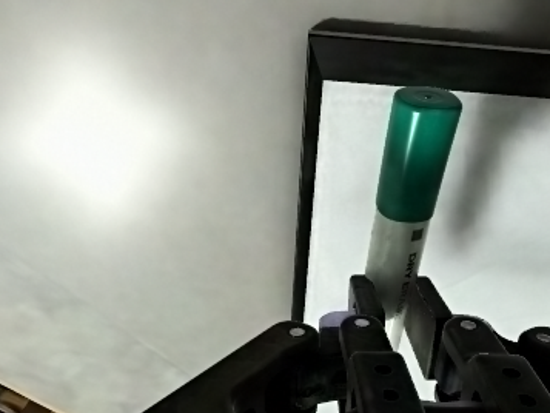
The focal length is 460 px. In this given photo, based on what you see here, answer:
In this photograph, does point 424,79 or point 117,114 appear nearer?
point 424,79

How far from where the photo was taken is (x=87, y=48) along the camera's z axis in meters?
0.27

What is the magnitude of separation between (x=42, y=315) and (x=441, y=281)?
0.972ft

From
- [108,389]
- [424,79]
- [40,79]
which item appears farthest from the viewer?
[108,389]

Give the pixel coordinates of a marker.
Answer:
(404, 253)

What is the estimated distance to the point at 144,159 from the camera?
0.29 metres

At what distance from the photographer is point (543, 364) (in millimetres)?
107

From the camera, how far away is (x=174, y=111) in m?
0.28

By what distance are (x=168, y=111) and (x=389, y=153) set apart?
17.3 centimetres

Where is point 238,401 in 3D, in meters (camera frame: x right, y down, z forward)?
(-0.008, 0.042, 0.092)

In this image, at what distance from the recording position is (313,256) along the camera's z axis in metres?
0.29

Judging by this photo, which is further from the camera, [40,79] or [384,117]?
[40,79]

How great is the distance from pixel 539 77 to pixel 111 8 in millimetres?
217

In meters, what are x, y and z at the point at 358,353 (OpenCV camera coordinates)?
(0.019, 0.034, 0.097)

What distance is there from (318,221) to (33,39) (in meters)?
0.18

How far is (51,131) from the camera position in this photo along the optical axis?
28.9cm

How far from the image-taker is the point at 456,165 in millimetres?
261

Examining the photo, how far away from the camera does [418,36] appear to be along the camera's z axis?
251 millimetres
